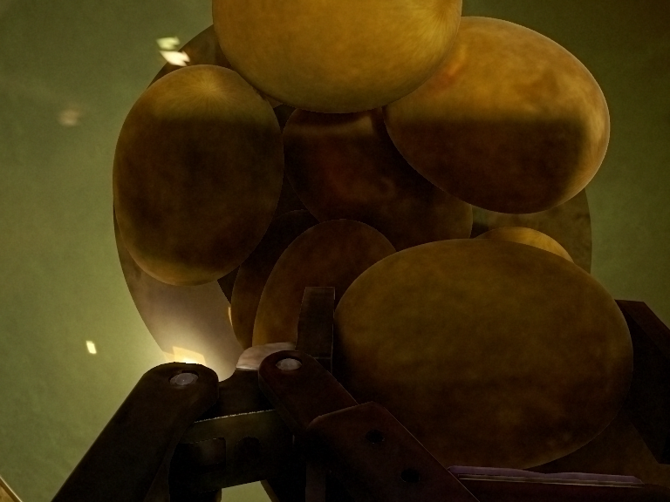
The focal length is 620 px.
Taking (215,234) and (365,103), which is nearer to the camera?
(365,103)

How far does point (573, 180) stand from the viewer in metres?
0.168

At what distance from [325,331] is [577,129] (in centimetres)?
8.6

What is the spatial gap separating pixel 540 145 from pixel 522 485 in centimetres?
9.7

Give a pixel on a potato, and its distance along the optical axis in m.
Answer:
(481, 114), 0.164 m

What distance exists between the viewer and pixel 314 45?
0.501 ft

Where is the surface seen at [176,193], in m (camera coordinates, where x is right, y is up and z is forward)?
(-0.047, 0.017, 0.184)

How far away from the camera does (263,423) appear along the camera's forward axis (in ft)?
0.365

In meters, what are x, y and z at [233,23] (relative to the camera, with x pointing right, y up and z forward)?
(-0.029, 0.064, 0.173)

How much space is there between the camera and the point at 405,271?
0.431 feet

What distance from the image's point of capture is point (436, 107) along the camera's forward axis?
0.171 meters

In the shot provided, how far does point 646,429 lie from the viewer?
0.440ft

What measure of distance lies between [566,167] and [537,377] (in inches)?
2.69

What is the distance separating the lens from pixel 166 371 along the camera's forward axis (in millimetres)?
111

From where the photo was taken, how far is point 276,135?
0.202 metres

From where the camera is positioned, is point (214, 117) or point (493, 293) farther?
point (214, 117)

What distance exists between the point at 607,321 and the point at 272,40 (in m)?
0.107
